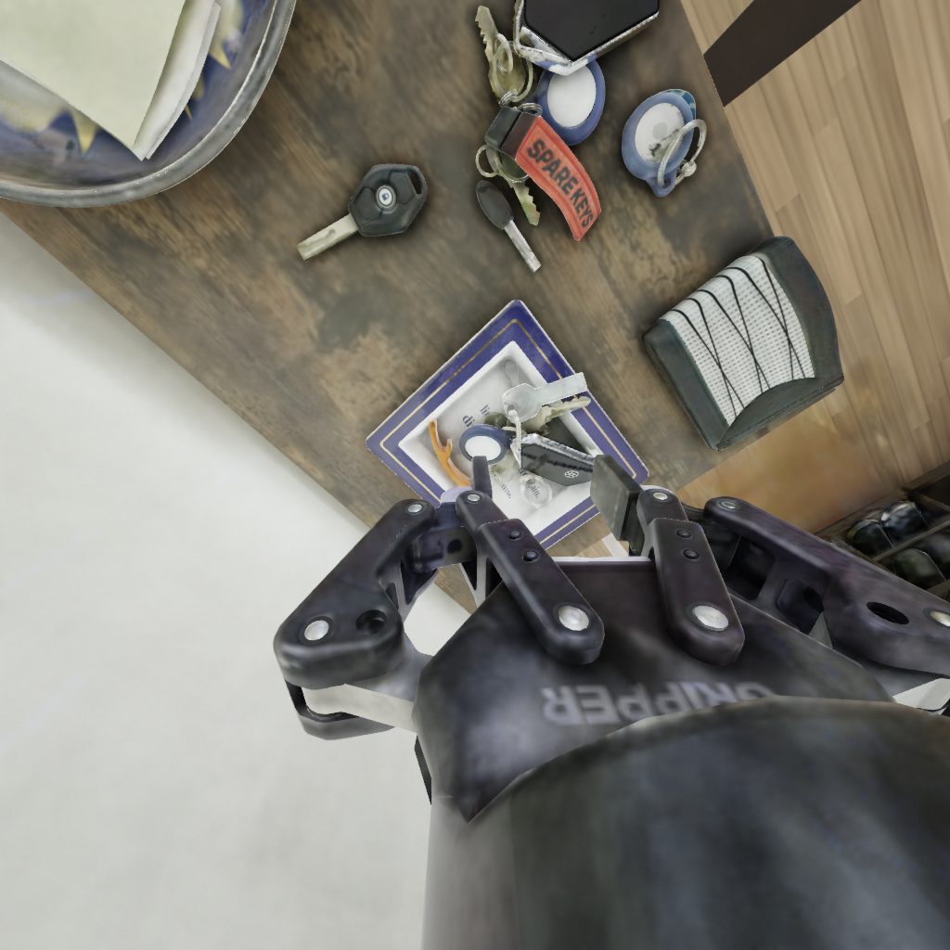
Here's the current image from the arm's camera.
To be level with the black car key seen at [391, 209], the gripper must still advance 10.5 cm.
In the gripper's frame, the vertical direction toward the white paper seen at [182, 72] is up.
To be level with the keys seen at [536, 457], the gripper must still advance 8.5 cm.
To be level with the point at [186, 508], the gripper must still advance 3.3 cm.
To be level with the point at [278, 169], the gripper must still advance 11.8 cm.
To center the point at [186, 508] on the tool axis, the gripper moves 19.7 cm left and 3.7 cm down.
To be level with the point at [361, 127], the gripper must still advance 11.7 cm.
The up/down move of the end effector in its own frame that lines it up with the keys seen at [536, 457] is 2.7 cm down.
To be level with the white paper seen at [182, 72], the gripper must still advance 9.7 cm.
